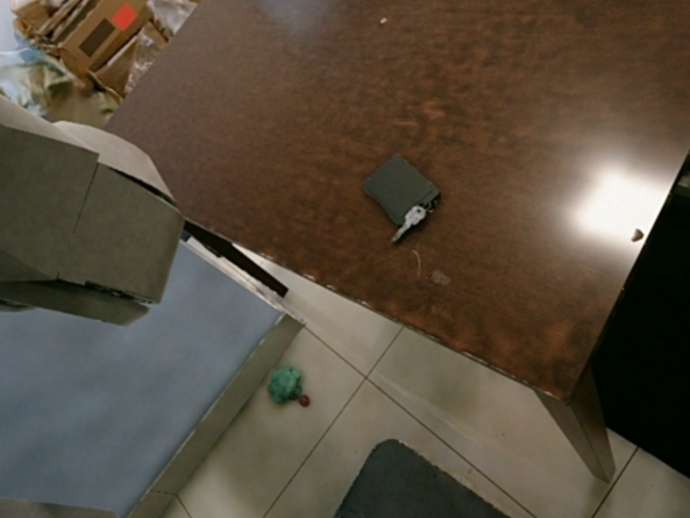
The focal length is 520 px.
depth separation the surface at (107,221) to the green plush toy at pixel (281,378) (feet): 4
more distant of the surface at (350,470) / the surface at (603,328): surface at (350,470)
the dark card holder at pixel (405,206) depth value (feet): 2
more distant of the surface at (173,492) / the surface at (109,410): surface at (173,492)
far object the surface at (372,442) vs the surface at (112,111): surface at (112,111)
